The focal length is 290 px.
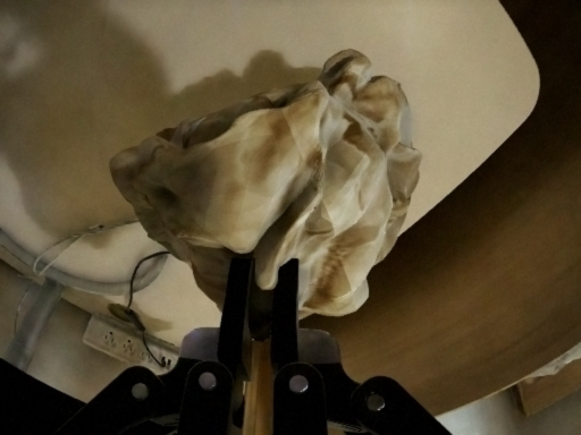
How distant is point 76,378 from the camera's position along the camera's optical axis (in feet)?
1.21

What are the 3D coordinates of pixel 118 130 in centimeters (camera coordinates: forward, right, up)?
(23.0, -16.2, 8.2)

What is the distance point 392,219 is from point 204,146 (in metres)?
0.11

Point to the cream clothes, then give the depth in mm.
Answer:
(270, 202), 86 mm

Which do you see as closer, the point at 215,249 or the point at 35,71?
the point at 215,249

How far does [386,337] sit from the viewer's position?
35.0 cm

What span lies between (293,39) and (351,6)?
51mm

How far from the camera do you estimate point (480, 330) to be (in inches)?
9.55

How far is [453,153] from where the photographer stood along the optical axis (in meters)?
0.24

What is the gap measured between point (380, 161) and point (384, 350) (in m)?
0.32

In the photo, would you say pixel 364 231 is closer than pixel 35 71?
Yes

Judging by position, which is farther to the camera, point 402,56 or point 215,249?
point 402,56

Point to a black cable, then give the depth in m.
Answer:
[135,323], 0.388 m

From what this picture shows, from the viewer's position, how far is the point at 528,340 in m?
0.19

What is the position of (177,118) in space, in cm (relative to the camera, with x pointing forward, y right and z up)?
(22.6, -9.7, 8.6)

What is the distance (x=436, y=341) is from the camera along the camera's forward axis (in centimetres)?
28.3

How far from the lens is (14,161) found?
0.790 ft

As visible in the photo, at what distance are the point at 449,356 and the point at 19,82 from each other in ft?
1.80

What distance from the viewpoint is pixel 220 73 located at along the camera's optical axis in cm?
20.3
